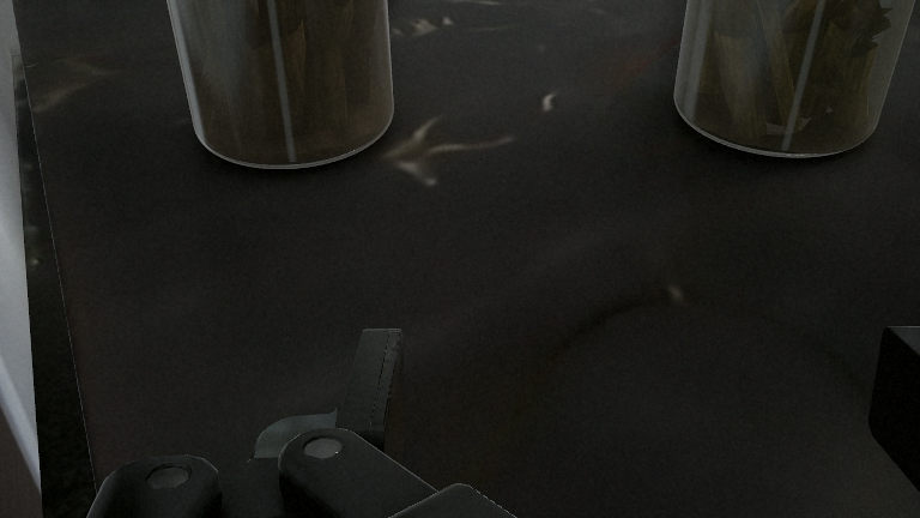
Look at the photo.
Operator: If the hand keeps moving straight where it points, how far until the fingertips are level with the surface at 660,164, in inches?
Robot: about 6.6in
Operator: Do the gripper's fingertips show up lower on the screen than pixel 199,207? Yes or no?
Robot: yes
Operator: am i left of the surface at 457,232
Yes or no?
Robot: no
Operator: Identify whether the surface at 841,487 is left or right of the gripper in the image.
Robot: right
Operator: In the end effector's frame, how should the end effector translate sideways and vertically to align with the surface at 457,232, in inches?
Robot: left 1.4in / down 0.7in
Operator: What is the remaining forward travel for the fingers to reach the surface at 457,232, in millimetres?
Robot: about 126mm
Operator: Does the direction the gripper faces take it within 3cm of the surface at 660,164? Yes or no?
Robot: no
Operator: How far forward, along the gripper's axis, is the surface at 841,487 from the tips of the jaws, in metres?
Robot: about 0.024m
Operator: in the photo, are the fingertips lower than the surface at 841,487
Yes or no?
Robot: no
